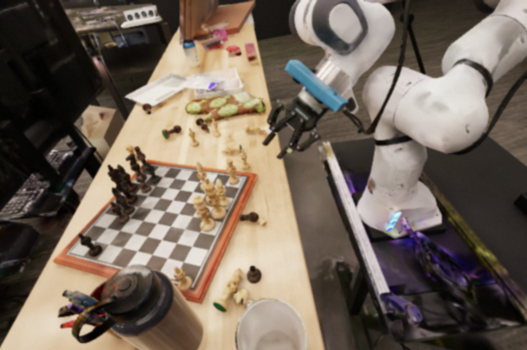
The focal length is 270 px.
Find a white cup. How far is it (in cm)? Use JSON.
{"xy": [262, 324], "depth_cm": 43.8}
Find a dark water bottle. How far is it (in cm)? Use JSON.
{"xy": [158, 334], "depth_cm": 35.2}
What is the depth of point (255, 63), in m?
1.405
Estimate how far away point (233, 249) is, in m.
0.604
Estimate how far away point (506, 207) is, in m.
0.785
